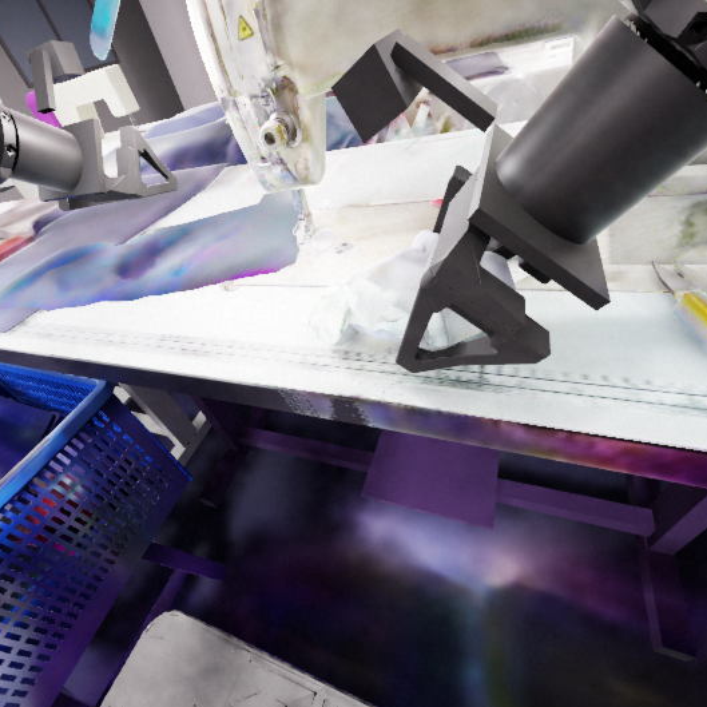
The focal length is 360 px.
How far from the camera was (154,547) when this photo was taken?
0.665 metres

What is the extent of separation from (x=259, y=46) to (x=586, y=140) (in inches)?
9.64

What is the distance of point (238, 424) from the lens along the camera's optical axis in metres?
1.026

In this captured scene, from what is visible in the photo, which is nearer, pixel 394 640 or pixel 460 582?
pixel 394 640

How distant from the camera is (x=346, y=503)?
0.908 meters

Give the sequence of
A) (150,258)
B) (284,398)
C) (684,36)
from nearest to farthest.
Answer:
1. (684,36)
2. (284,398)
3. (150,258)

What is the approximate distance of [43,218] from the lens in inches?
27.50

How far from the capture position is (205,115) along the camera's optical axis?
1.296 meters

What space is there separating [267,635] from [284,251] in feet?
2.560

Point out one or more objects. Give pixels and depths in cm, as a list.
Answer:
- blue crate (26, 632): 43.0 cm

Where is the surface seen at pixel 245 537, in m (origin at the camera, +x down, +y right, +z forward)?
(0.473, -0.280, 0.881)

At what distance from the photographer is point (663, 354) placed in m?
0.222

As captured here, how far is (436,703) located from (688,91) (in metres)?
0.851

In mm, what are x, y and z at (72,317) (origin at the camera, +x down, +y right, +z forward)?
(-41, -326, 401)

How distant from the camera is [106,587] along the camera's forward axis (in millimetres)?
531

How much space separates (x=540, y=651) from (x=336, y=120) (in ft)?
3.520

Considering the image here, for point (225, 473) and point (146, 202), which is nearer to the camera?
point (146, 202)

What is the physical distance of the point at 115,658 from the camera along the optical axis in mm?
725
